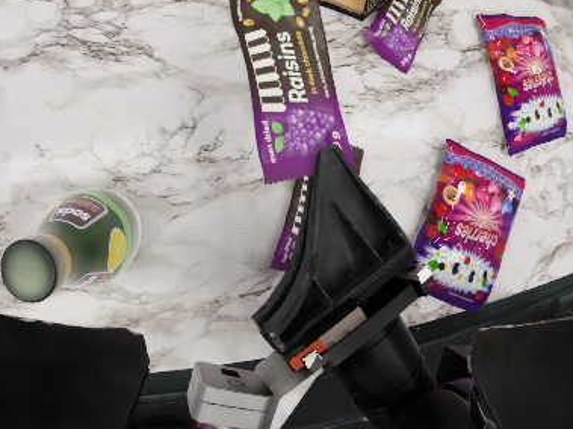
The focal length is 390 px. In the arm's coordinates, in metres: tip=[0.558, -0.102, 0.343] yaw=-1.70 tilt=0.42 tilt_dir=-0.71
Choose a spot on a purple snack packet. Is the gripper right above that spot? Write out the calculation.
Purple snack packet: pixel (286, 114)
Where the gripper would land: (217, 220)
Error right in the image ~ 0.032 m
Error up in the image ~ 0.074 m
Image right, in the arm's axes = (cos(yaw), sin(yaw)) = (cos(-1.70), sin(-1.70)) = (-0.129, -0.992)
Image up, in the arm's axes = (-sin(yaw), cos(yaw)) = (0.992, -0.129)
Move = error right * image right + error up * image up = 0.032 * (-0.129, -0.992) + 0.074 * (0.992, -0.129) = (0.069, -0.041) m
Target = tip + move = (0.558, -0.102) + (0.069, -0.041) = (0.627, -0.143) m
Length of the move = sqrt(0.069**2 + (-0.041)**2) = 0.080 m
Lined up (within 0.02 m)? 0.080 >= 0.02, so no
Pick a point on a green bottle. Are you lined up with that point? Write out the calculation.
Green bottle: pixel (109, 227)
Where the gripper would land: (217, 220)
Error right in the image ~ -0.074 m
Error up in the image ~ 0.005 m
Image right, in the arm's axes = (cos(yaw), sin(yaw)) = (cos(-1.70), sin(-1.70)) = (-0.129, -0.992)
Image up, in the arm's axes = (-sin(yaw), cos(yaw)) = (0.992, -0.129)
Move = error right * image right + error up * image up = -0.074 * (-0.129, -0.992) + 0.005 * (0.992, -0.129) = (0.015, 0.073) m
Target = tip + move = (0.558, -0.102) + (0.015, 0.073) = (0.573, -0.029) m
Length of the move = sqrt(0.015**2 + 0.073**2) = 0.075 m
Lined up (within 0.02 m)? 0.075 >= 0.02, so no
